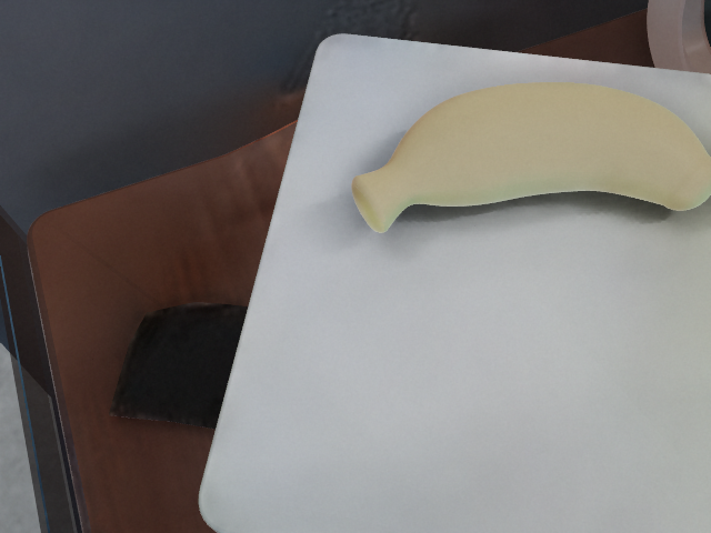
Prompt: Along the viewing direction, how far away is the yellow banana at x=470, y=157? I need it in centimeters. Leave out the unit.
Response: 21.9

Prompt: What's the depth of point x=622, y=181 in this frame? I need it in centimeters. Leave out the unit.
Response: 22.2

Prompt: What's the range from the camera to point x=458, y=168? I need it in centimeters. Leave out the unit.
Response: 21.9

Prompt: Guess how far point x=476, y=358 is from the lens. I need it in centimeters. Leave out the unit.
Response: 21.9

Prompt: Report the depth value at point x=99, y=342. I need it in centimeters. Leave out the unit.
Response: 33.5

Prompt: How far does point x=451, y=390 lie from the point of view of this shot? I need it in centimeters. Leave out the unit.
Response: 21.6

